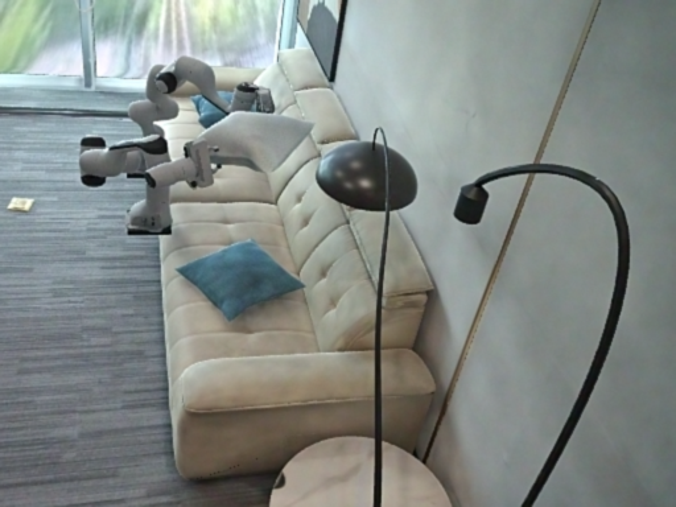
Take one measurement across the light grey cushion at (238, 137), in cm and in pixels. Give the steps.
Real size ≈ 37.4 cm
Edge pixels: (203, 132), (295, 147)
Size in pixels = sqrt((295 - 203)^2 + (147 - 132)^2) = 93 px
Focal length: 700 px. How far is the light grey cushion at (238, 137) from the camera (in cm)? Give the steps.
Distance from the camera = focal length * real size / size in pixels = 700 * 37.4 / 93 = 281.5 cm
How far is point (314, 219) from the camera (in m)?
3.38
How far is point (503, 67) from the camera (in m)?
2.26
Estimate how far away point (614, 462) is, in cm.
177.9
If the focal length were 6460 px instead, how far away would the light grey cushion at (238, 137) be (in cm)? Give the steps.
Distance from the camera = focal length * real size / size in pixels = 6460 * 37.4 / 93 = 2597.9 cm
